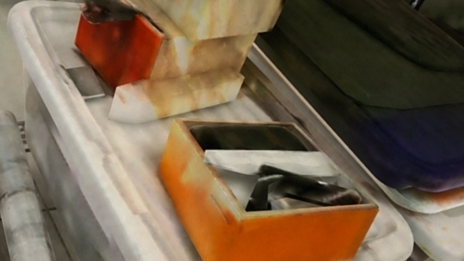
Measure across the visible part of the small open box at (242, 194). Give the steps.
True size ~ 15.1 cm
Edge pixels: (173, 204), (351, 179)
Size in pixels = sqrt((351 - 173)**2 + (204 - 179)**2) = 180 px
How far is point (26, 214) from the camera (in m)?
0.525
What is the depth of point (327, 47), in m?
0.614
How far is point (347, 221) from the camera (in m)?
0.407
